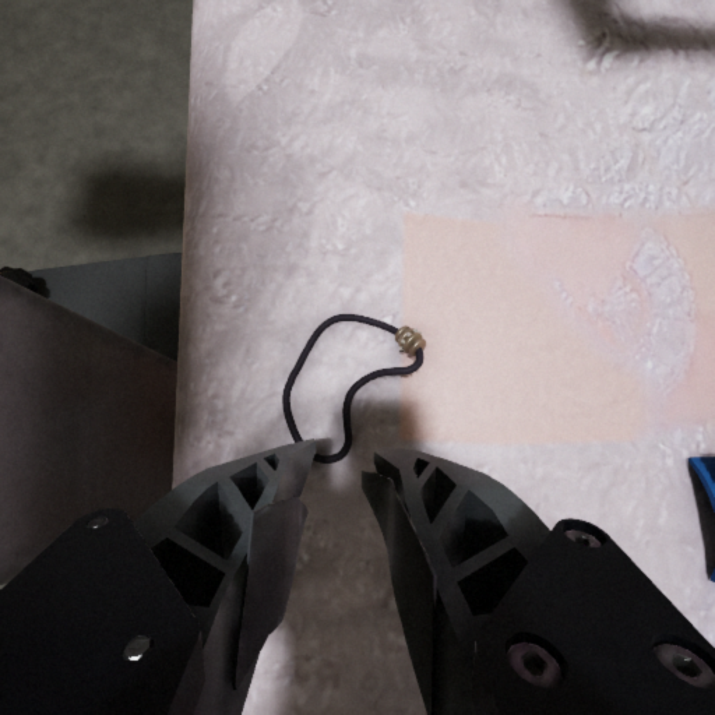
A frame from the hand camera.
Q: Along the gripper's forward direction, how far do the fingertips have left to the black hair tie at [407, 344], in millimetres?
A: 50 mm
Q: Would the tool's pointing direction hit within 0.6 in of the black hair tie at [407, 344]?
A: no
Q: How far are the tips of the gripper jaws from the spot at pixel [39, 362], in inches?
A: 5.4 in
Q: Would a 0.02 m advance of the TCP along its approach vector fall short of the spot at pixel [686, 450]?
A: yes
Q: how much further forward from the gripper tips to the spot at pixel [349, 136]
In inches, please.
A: 4.4 in
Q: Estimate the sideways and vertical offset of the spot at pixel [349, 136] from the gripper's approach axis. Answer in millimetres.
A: right by 2 mm; up by 121 mm
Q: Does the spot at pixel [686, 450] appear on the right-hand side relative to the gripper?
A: yes
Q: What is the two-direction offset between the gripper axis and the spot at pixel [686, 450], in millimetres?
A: right by 144 mm; down by 17 mm
